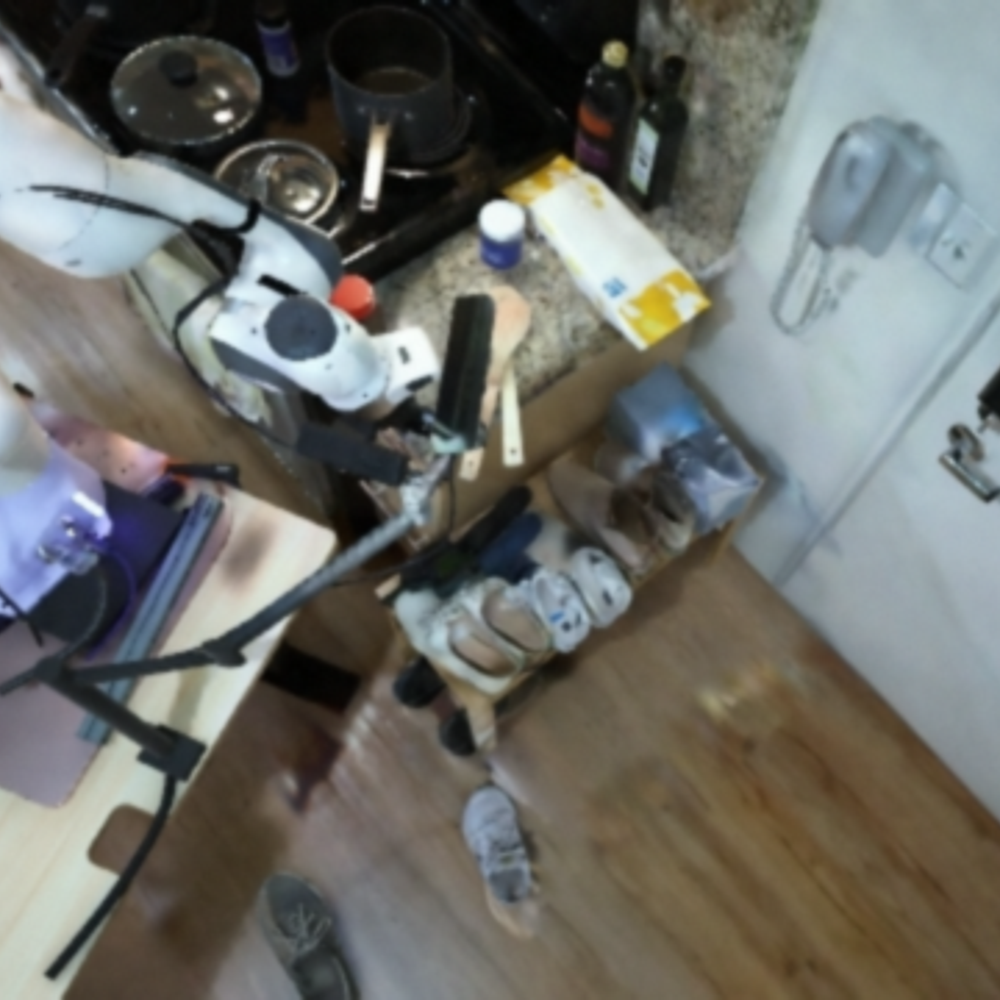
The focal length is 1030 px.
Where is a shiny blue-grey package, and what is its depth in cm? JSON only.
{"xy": [643, 420], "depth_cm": 175.9}
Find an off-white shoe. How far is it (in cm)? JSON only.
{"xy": [443, 640], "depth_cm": 165.6}
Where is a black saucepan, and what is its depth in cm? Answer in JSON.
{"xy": [373, 87], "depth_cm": 157.0}
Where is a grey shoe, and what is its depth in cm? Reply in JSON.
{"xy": [318, 962], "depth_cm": 187.4}
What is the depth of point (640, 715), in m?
2.161
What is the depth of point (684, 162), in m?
1.602
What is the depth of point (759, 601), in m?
2.305
